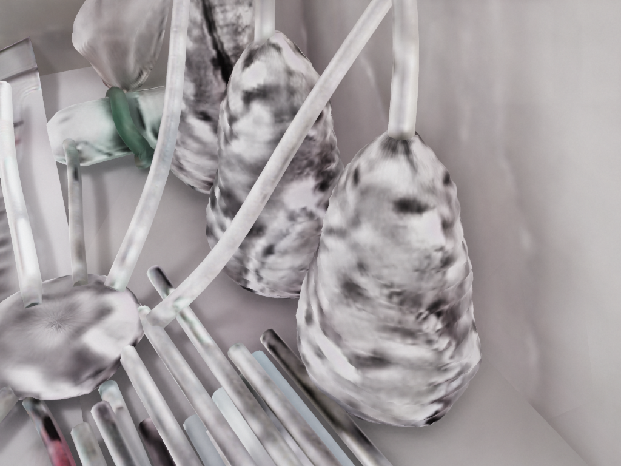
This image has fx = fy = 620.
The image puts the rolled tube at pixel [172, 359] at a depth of 22 cm.
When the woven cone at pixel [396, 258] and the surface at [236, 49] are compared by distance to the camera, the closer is the woven cone at pixel [396, 258].
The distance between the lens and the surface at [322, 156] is 24 cm.
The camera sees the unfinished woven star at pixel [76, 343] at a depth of 22 cm.
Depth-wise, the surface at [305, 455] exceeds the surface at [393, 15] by 3 cm.
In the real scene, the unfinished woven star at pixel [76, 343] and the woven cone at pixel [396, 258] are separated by 12 cm, point to point.
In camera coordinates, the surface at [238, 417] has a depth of 21 cm.
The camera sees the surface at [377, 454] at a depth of 19 cm.
